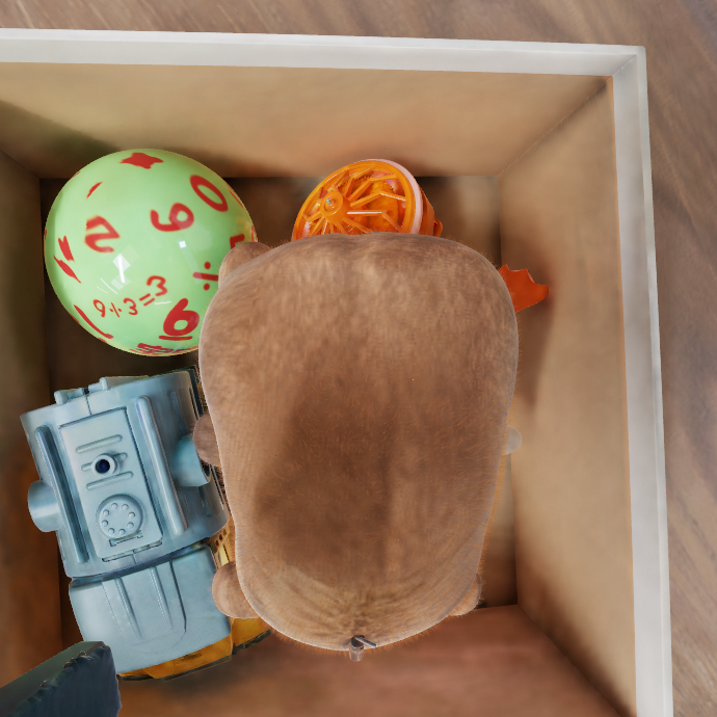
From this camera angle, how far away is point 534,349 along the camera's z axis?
22.1 centimetres

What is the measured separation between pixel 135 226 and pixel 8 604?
12.3 cm

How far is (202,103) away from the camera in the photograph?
17.0 centimetres

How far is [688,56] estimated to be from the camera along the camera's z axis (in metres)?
0.26

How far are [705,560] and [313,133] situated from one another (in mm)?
240

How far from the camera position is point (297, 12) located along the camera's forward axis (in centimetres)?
24.2

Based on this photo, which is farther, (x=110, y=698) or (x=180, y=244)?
(x=180, y=244)

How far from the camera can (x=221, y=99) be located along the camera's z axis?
167mm

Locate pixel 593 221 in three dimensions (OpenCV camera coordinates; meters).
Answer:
(0.068, -0.040, 0.175)

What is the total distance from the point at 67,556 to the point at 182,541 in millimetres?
32

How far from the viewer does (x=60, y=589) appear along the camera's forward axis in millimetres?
229

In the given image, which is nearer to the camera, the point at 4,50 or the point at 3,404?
the point at 4,50

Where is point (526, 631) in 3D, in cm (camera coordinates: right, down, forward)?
(6.3, 10.2, 22.6)

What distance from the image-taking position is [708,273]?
0.26 m

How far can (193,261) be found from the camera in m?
0.17

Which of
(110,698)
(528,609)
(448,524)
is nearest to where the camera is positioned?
(110,698)

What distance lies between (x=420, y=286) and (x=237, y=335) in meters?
0.04
